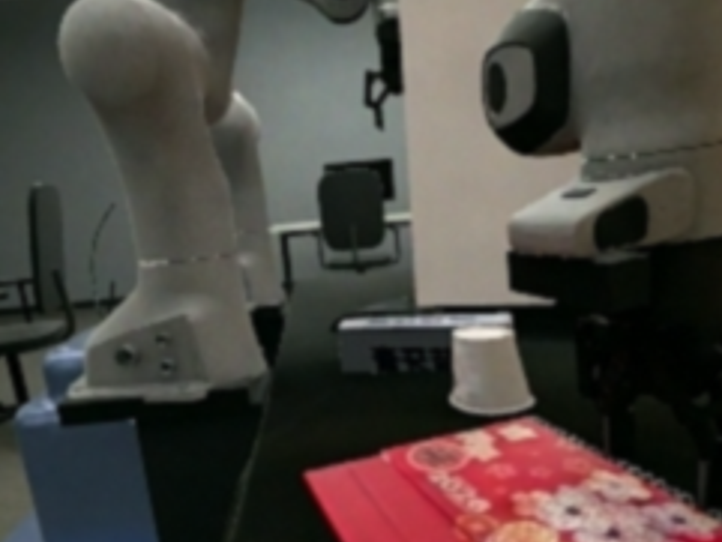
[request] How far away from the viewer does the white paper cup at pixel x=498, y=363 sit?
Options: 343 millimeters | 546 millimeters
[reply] 546 millimeters
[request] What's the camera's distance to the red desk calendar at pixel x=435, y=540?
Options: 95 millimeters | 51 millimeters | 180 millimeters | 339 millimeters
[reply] 339 millimeters
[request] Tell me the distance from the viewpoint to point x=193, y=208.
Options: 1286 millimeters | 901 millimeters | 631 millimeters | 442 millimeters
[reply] 631 millimeters
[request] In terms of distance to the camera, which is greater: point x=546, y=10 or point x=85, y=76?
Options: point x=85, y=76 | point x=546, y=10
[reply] point x=85, y=76
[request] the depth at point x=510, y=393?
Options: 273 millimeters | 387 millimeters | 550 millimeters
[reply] 550 millimeters
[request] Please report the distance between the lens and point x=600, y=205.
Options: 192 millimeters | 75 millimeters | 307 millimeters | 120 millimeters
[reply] 307 millimeters
